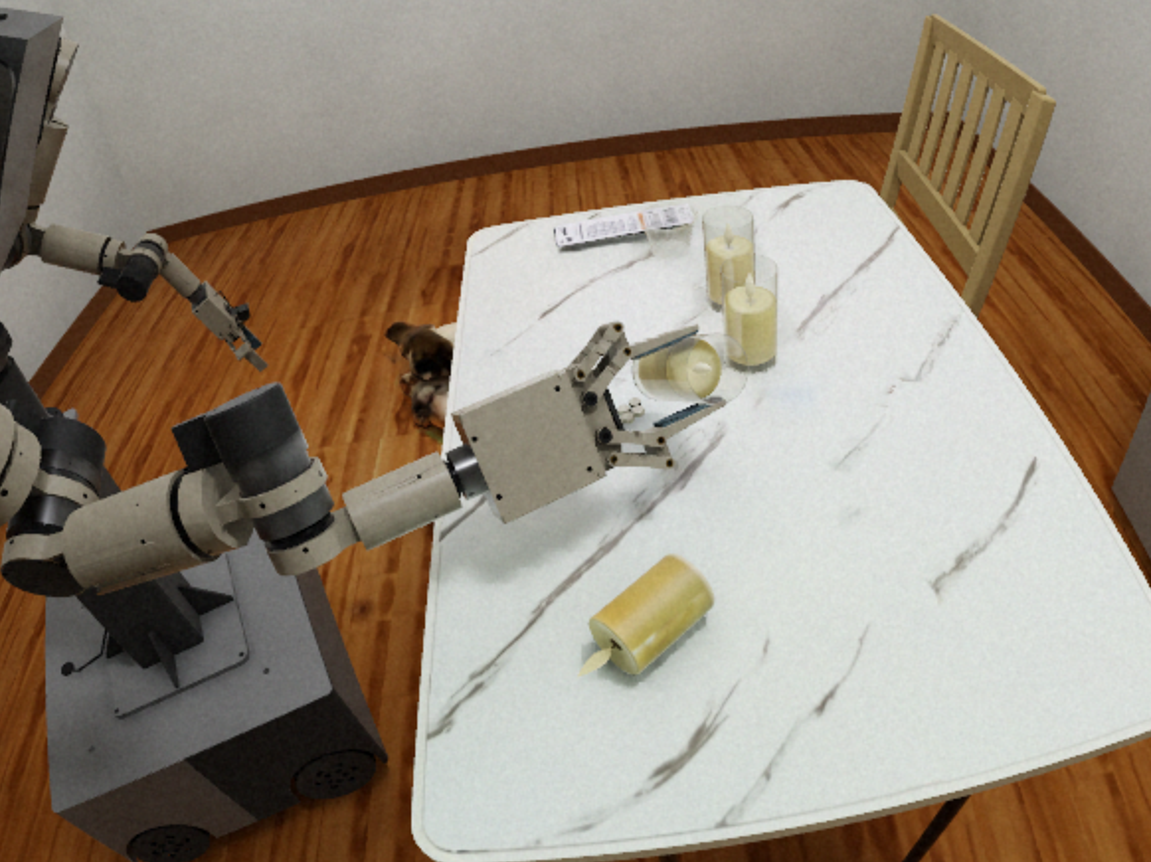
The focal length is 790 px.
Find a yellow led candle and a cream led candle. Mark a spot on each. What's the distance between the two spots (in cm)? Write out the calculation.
Yellow led candle: at (631, 631), depth ≈ 48.6 cm
Cream led candle: at (679, 372), depth ≈ 55.9 cm
Gap in the image plane ≈ 17.3 cm
Depth gap = 55.9 − 48.6 = 7.3 cm
Distance = √(gap in the image plane² + depth gap²) = √(17.3² + 7.3²) = 18.8 cm
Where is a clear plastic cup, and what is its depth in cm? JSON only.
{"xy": [661, 218], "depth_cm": 91.7}
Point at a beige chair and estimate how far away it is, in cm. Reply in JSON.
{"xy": [997, 194], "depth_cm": 112.2}
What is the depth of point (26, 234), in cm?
107.4
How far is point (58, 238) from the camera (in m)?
1.101
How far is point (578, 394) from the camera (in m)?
0.554
